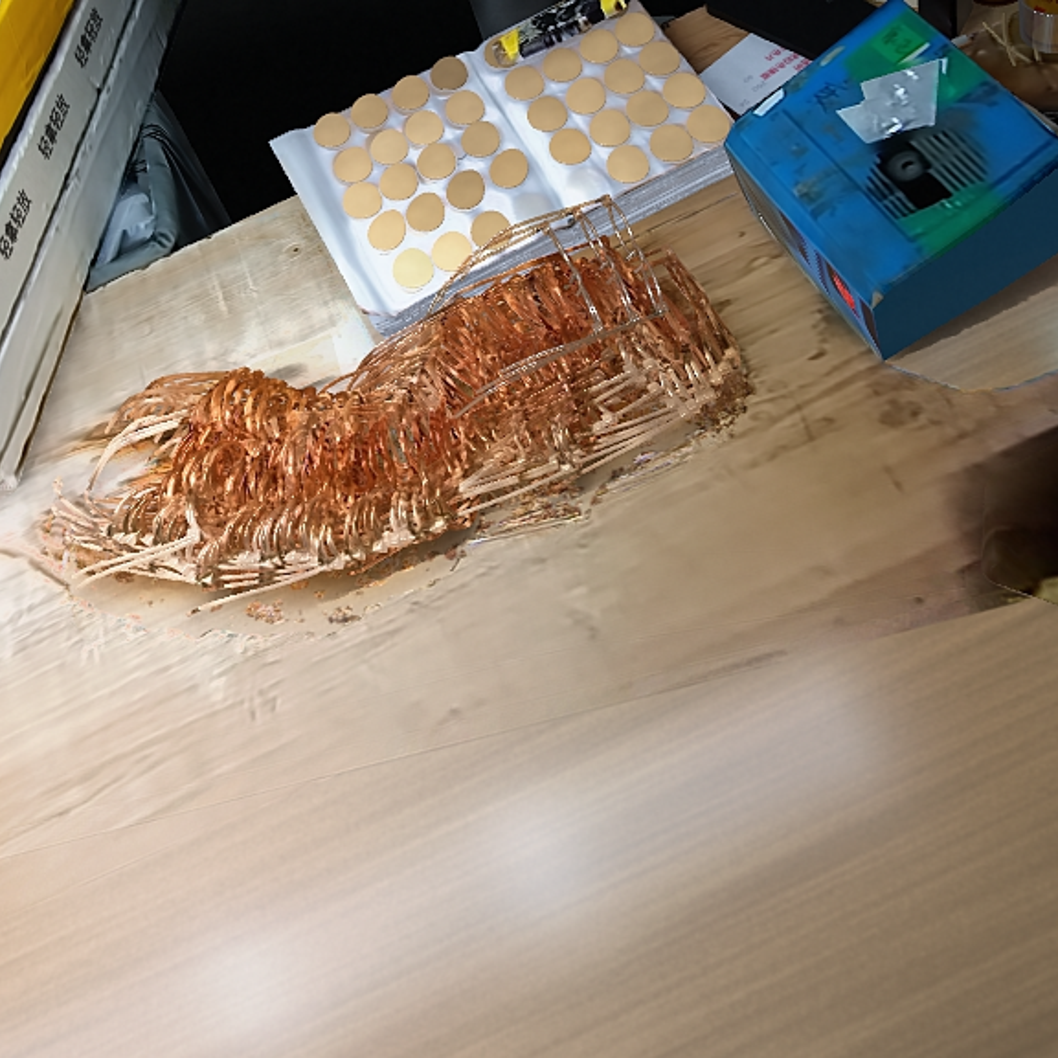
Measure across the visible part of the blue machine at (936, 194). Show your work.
True size: about 25.5 cm
Edge pixels: (824, 52), (1008, 286)
Size in the image = sqrt((1008 - 824)^2 + (286 - 52)^2) = 298 px
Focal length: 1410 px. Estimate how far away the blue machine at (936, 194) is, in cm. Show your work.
Distance = focal length * true size / size in the image = 1410 * 25.5 / 298 = 120.7 cm
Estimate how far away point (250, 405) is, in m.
1.211
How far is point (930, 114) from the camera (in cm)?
112.7
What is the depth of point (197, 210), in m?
1.549
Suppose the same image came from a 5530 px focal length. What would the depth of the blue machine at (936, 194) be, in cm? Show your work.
Distance = focal length * true size / size in the image = 5530 * 25.5 / 298 = 473.2 cm
